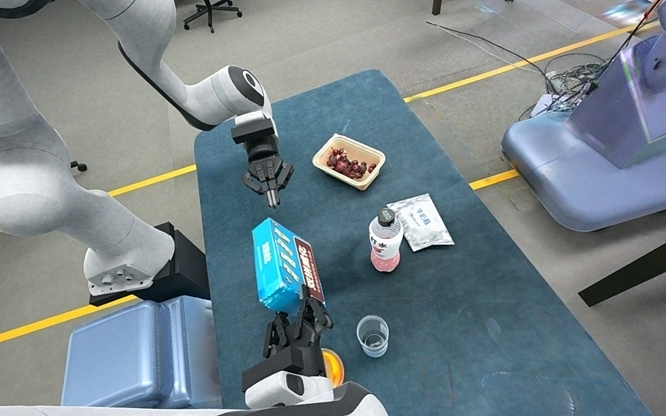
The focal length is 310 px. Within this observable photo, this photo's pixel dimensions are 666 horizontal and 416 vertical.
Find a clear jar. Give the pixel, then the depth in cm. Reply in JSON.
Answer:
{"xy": [373, 334], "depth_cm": 65.2}

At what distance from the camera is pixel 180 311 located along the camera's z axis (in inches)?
31.36

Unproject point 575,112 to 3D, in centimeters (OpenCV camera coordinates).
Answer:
(106.9, -42.4, 137.5)

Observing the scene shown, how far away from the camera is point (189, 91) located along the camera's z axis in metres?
0.687

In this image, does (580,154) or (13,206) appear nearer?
(13,206)

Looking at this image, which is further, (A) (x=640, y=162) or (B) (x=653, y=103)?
(A) (x=640, y=162)

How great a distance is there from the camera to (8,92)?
17.26 inches

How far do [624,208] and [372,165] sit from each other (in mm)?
1067

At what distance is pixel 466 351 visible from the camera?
23.99 inches

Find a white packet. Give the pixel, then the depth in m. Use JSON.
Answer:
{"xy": [423, 230], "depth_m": 0.733}

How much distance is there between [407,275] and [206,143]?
0.802m

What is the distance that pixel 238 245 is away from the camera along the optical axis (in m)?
0.825

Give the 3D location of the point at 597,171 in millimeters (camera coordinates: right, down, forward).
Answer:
(1098, -153, 1296)

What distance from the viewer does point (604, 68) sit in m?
1.184

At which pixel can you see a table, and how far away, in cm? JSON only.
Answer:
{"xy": [628, 277], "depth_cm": 108.0}

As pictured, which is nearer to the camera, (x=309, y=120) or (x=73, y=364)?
(x=73, y=364)

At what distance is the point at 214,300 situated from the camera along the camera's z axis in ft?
2.449

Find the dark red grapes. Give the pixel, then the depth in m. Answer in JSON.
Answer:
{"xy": [354, 167], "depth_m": 0.850}

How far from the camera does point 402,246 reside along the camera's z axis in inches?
29.68

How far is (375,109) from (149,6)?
716 mm

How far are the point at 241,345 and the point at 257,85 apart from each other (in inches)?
23.19
